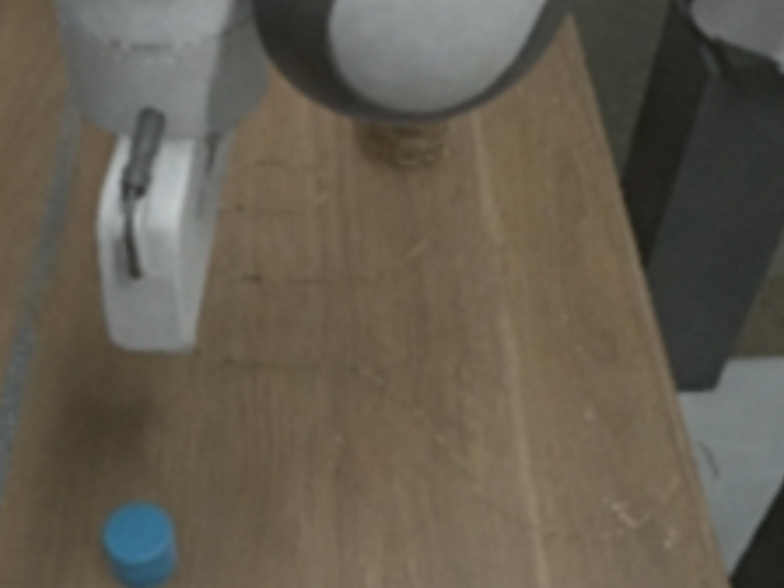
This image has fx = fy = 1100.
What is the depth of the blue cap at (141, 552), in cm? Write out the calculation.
Physical span: about 5.1 cm
Edge pixels: (129, 504), (150, 587)
Span in the image = sqrt((150 - 129)^2 + (587 - 504)^2) = 86 px
Distance = focal length * physical span / span in the image = 1100 * 5.1 / 86 = 65.2 cm
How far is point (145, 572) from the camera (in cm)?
65.1
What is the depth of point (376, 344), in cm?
80.2
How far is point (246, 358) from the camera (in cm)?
79.1
